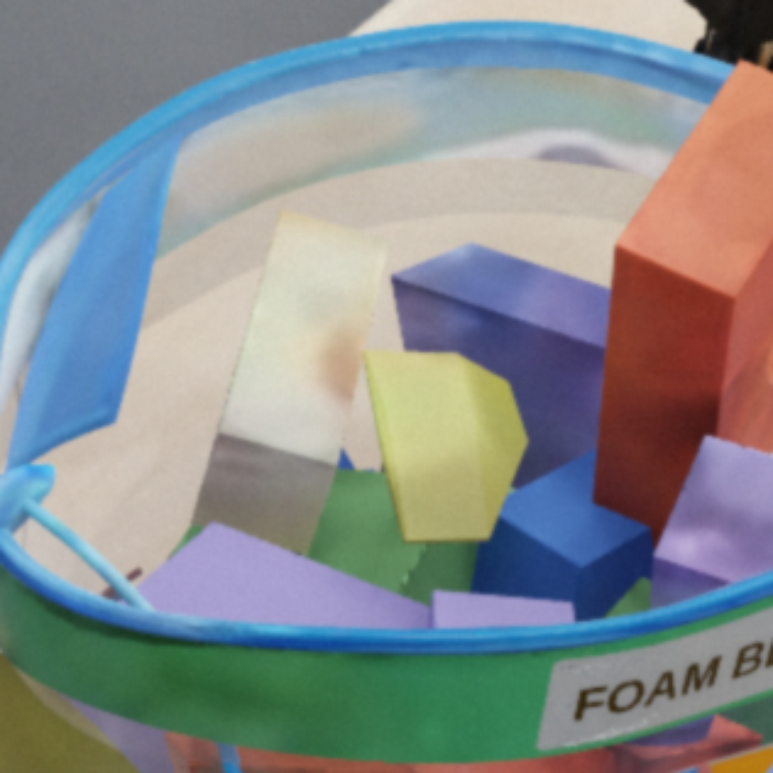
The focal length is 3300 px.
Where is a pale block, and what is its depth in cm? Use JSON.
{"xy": [262, 453], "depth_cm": 91.4}
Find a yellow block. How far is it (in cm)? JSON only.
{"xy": [443, 431], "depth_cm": 91.1}
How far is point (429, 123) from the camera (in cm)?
100.8
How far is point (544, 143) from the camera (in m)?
1.014
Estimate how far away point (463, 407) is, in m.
0.920
